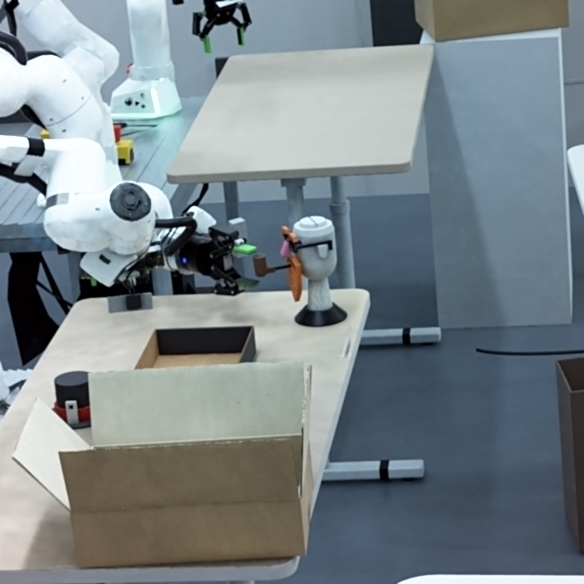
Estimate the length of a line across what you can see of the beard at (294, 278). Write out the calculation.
Actual size ≈ 9.2 cm
Endpoints: (292, 255), (297, 301)
Size in pixels = √((297 - 292)² + (301 - 255)²) = 46 px
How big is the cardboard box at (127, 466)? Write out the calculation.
Actual size ≈ 43.2 cm
Endpoints: (27, 472), (310, 457)
Size in pixels = √((310 - 27)² + (472 - 457)²) = 283 px
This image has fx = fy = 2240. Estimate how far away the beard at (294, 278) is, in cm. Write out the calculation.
Distance from the camera = focal length · actual size / size in pixels = 2240 · 9.2 / 46 = 448.0 cm
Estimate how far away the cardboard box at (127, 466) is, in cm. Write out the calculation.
Distance from the camera = focal length · actual size / size in pixels = 2240 · 43.2 / 283 = 341.9 cm
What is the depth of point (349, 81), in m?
6.175
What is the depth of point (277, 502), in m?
3.372
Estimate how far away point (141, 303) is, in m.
3.777
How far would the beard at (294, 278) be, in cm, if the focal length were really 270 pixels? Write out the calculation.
Distance from the camera = focal length · actual size / size in pixels = 270 · 9.2 / 46 = 54.0 cm
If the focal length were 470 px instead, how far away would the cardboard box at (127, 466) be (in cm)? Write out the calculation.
Distance from the camera = focal length · actual size / size in pixels = 470 · 43.2 / 283 = 71.7 cm
